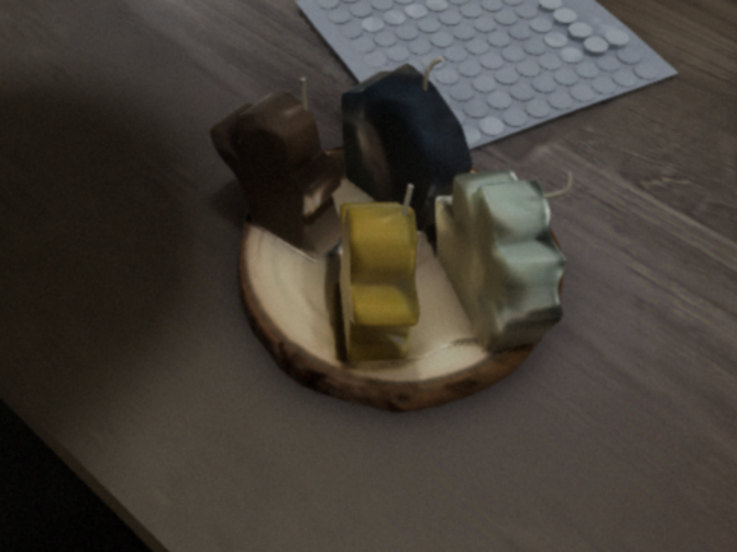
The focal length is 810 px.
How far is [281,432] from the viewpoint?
0.25m

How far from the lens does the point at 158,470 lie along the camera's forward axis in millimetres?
236

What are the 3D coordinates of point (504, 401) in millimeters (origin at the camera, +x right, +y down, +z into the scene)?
(43, 40, 261)

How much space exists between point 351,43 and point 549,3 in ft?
0.30

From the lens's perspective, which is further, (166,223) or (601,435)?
(166,223)

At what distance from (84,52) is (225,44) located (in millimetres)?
62

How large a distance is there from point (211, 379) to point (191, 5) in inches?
7.84

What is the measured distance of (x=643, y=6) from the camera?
39.3cm

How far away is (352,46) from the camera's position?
357 mm

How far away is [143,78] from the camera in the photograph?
34.1cm

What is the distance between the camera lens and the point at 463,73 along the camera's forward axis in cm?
35.1

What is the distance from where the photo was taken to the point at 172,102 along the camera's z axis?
1.094 ft

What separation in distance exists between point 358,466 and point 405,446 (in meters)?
0.02

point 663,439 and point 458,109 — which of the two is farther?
point 458,109

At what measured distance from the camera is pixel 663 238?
1.008 ft

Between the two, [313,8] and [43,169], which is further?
[313,8]

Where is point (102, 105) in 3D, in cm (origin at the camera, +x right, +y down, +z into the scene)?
(-11.0, -7.1, 33.0)
